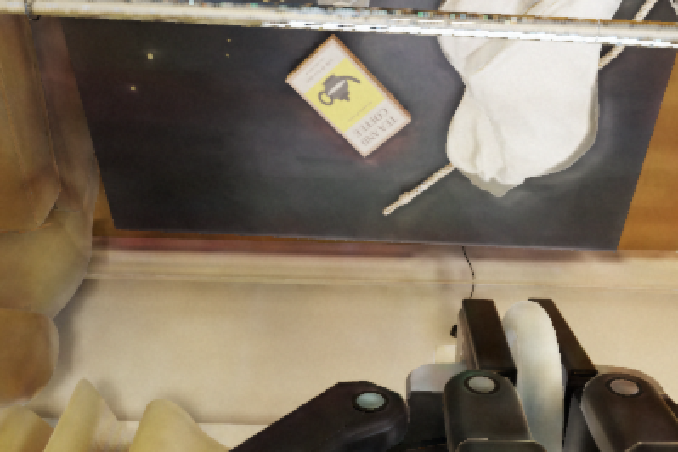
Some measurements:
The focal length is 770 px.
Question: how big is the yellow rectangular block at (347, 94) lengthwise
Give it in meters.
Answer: 0.177 meters

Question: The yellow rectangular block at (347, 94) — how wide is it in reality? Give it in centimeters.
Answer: 10.2 centimeters

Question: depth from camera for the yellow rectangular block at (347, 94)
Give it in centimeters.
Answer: 116.8 centimeters

